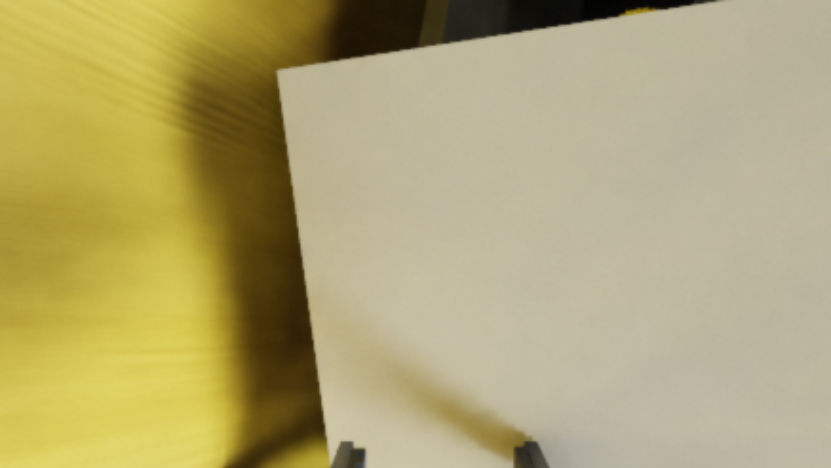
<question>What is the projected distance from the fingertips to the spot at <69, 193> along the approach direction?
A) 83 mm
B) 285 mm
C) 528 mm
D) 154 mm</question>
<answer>A) 83 mm</answer>
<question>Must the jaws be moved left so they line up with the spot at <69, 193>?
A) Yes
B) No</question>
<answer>A) Yes</answer>
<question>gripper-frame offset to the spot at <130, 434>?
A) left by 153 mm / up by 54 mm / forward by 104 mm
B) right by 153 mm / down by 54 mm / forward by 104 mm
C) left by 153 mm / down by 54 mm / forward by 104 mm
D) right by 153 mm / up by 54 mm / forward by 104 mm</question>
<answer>C) left by 153 mm / down by 54 mm / forward by 104 mm</answer>
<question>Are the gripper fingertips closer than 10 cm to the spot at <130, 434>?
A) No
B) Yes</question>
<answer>A) No</answer>
